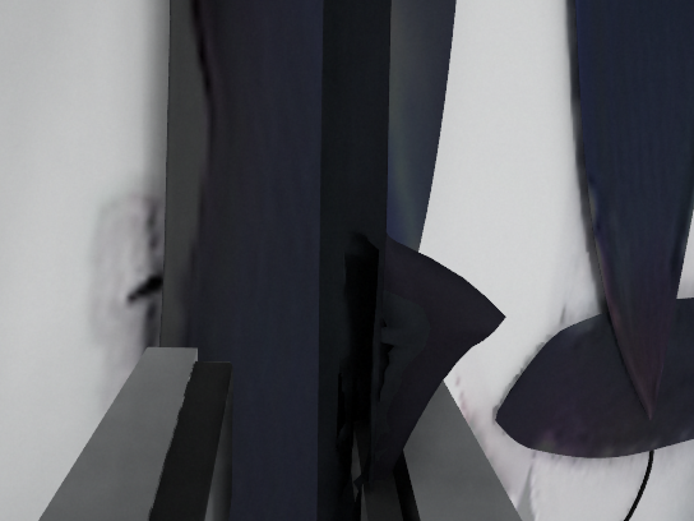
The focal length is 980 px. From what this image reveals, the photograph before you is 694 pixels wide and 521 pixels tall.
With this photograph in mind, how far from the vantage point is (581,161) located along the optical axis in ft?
0.644

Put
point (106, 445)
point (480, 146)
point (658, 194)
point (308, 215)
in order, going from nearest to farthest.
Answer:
point (106, 445)
point (308, 215)
point (480, 146)
point (658, 194)

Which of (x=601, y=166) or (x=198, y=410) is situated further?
(x=601, y=166)

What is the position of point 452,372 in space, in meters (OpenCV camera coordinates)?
(0.019, 0.020, 0.176)

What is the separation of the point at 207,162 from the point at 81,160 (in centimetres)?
1.6

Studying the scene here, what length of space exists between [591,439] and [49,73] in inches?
6.13

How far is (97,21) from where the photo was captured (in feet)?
0.358

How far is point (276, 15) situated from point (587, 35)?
0.080 metres

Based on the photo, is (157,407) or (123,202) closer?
(157,407)

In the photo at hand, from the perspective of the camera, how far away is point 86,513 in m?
0.053

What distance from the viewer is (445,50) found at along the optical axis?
0.499 feet

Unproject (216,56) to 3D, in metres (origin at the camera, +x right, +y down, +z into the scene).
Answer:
(-0.016, -0.025, 0.118)

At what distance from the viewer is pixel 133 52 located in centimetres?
11.4

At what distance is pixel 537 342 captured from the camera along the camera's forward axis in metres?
0.197

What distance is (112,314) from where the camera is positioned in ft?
0.388

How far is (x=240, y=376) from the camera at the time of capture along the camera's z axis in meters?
0.132

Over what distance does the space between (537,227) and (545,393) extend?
35 mm
